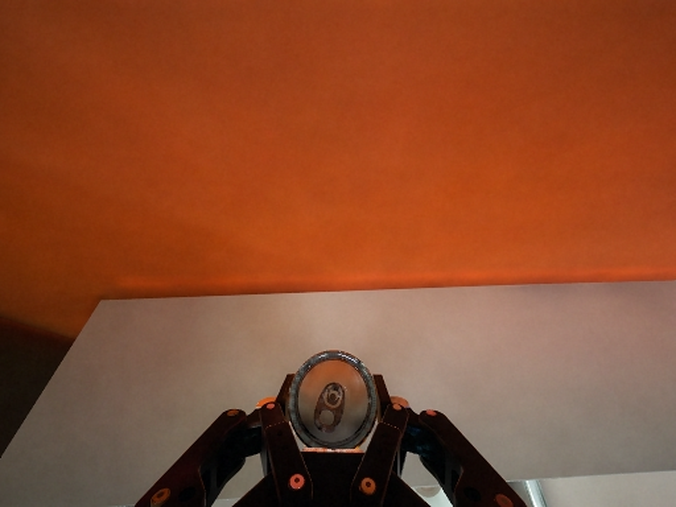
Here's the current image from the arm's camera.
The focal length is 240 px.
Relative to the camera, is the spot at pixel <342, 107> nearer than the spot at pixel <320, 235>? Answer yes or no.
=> Yes.
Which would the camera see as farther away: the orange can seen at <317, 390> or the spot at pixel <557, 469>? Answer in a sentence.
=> The spot at pixel <557, 469> is the more distant one.
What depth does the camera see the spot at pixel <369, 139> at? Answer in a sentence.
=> It's about 14.6 centimetres away.
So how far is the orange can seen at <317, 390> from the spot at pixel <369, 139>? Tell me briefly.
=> ~15.7 centimetres
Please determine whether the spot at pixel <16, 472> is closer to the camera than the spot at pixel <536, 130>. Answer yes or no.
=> No.
